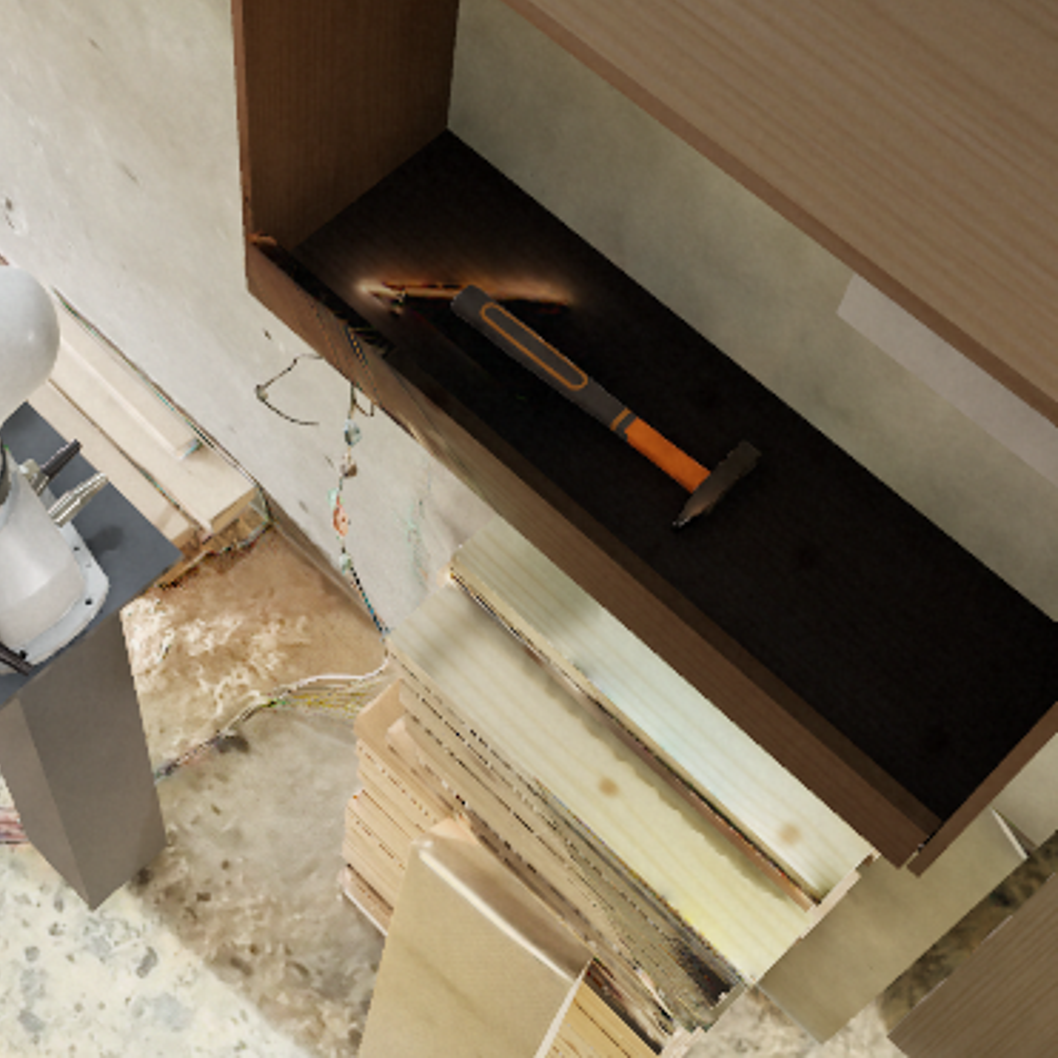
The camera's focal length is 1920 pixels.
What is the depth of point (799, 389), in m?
1.56
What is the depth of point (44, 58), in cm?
236.5
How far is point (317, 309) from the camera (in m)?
1.57
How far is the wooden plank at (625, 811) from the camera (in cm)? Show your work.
Physical span ~ 47.4 cm
Edges: (410, 615), (782, 955)
Span in pixels = sqrt((782 - 410)**2 + (955 - 615)**2) = 504 px
Distance from the camera = focal length * physical span / span in pixels = 1920 * 47.4 / 504 = 180.6 cm
